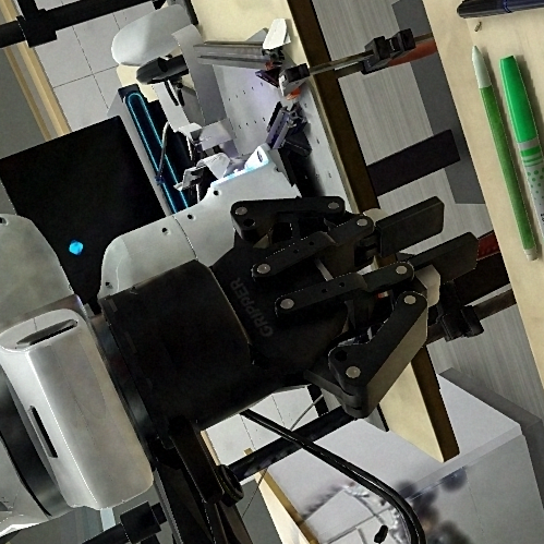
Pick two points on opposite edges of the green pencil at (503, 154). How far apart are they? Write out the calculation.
True size ≈ 14.4 cm
Edge pixels: (474, 45), (532, 260)
Size in the image = √((532 − 474)² + (260 − 45)²) = 223 px
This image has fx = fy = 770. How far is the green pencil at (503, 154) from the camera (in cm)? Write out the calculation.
Depth = focal length × true size / size in the image = 770 × 14.4 / 223 = 49.7 cm
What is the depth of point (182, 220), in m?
0.892
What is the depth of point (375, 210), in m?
0.399
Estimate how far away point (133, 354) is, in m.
0.317
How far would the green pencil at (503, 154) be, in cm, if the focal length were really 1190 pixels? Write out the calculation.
Depth = focal length × true size / size in the image = 1190 × 14.4 / 223 = 76.8 cm
